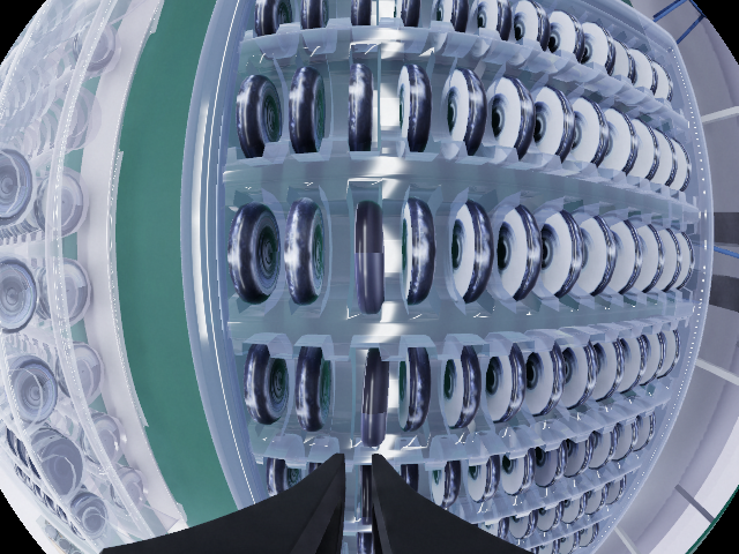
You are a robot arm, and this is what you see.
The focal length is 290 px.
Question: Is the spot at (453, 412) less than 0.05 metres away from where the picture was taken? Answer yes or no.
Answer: No

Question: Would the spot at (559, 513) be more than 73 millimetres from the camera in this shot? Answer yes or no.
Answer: Yes

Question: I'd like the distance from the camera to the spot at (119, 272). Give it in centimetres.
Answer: Depth: 13.2 centimetres.

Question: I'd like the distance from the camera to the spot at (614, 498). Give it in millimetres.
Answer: Maybe 110 millimetres.

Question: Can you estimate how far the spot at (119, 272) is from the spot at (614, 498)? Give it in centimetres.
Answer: It's about 35.9 centimetres.

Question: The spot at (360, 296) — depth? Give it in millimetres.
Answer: 87 millimetres.

